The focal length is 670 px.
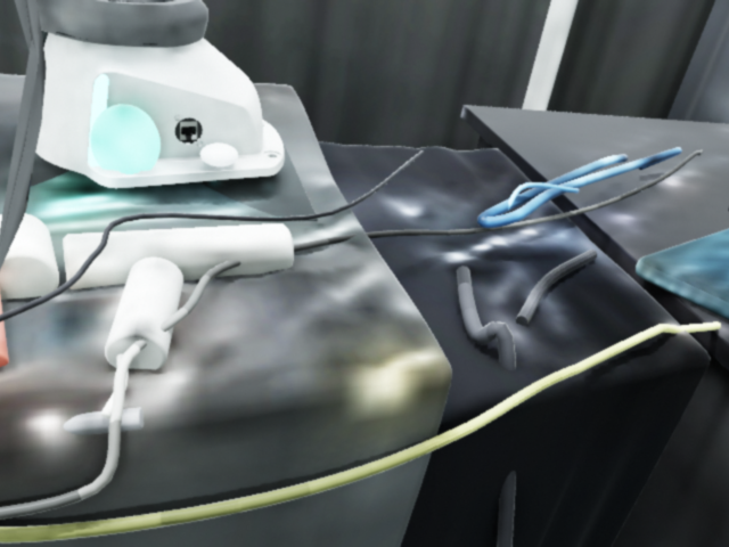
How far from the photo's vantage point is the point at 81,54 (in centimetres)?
53.3

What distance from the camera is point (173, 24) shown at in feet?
1.771

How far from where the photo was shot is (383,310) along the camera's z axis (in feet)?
1.600

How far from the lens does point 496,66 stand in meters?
1.571

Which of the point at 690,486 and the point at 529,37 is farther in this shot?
the point at 529,37

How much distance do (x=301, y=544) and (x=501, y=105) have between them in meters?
1.373

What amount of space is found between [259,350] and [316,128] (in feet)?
3.848

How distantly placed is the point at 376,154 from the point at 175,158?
386 mm

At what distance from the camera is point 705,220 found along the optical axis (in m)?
0.976

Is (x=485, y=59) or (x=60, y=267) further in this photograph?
(x=485, y=59)

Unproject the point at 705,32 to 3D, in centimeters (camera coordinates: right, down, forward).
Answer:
(87.1, -61.5, 169.1)

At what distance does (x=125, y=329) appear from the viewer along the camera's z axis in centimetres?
38.9

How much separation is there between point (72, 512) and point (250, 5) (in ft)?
3.908

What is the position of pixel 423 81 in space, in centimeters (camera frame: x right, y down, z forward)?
(13.6, -44.4, 154.5)

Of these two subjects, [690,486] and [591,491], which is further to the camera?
[690,486]

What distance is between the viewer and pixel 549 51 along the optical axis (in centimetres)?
147.8

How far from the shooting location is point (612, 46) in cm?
163.5
